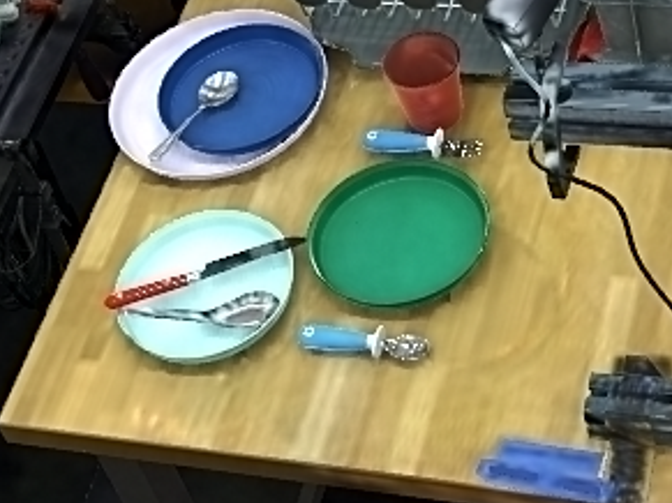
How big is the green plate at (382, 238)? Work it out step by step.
Real span: about 18.1 cm
Edge pixels: (307, 234), (488, 234)
Span in pixels = 488 - 307 = 181 px
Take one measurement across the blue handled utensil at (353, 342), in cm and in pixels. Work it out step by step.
Real span: about 12.4 cm
Edge pixels: (300, 342), (428, 342)
Span in pixels = 428 - 300 = 128 px
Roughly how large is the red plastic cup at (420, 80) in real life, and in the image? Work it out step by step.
Real span: about 10.4 cm
Edge pixels: (418, 32), (424, 133)
Span in pixels = sqrt((424 - 418)^2 + (133 - 32)^2) = 101 px
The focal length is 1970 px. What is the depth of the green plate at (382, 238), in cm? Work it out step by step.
Distance from the camera = focal length * real span / span in pixels = 1970 * 18.1 / 181 = 197.0 cm
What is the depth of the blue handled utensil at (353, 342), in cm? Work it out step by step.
Distance from the camera = focal length * real span / span in pixels = 1970 * 12.4 / 128 = 190.8 cm
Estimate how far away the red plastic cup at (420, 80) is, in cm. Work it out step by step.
Distance from the camera = focal length * real span / span in pixels = 1970 * 10.4 / 101 = 202.9 cm
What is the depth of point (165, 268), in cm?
201.5
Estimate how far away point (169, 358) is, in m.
1.915
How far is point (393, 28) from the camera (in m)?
2.135
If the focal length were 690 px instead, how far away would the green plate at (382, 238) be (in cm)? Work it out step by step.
Distance from the camera = focal length * real span / span in pixels = 690 * 18.1 / 181 = 69.0 cm
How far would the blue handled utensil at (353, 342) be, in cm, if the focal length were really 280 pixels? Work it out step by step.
Distance from the camera = focal length * real span / span in pixels = 280 * 12.4 / 128 = 27.1 cm
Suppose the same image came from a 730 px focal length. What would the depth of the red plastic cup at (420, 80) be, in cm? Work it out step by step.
Distance from the camera = focal length * real span / span in pixels = 730 * 10.4 / 101 = 75.2 cm
